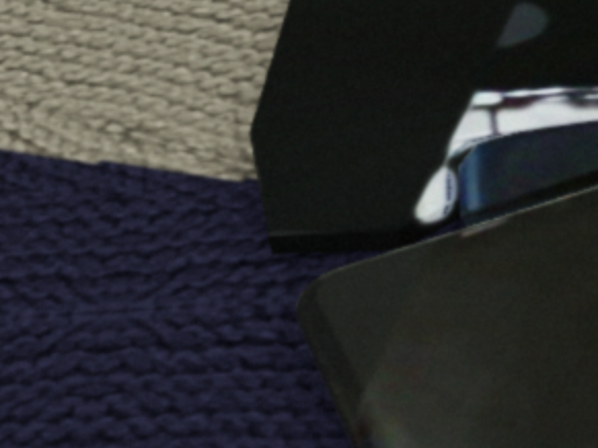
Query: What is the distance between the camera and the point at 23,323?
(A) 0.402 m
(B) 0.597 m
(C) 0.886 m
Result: A
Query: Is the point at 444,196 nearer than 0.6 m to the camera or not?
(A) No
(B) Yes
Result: B
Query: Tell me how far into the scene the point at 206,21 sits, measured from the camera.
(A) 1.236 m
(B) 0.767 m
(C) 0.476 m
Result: C
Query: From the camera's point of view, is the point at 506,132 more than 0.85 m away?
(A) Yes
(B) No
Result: B
